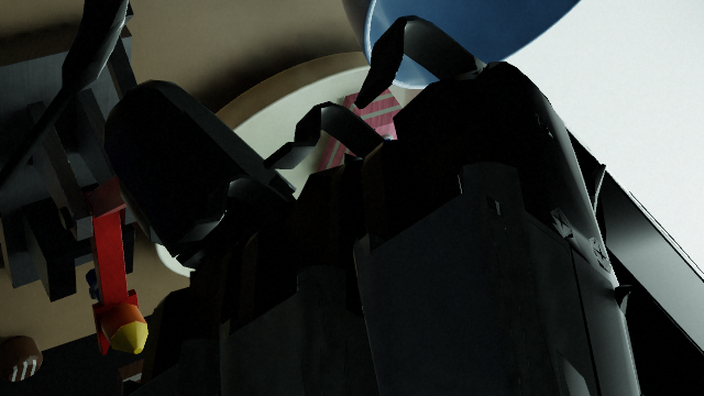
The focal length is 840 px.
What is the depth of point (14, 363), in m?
0.526
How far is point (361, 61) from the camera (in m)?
0.450
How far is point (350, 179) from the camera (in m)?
0.088
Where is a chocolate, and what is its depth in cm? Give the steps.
Location: (12, 350)
Edge pixels: (21, 335), (21, 380)
Size in the image = 380 - 335 = 45 px
Physical size ≈ 3.0 cm
Depth = focal length · physical size / size in the image = 840 · 3.0 / 45 = 56.0 cm
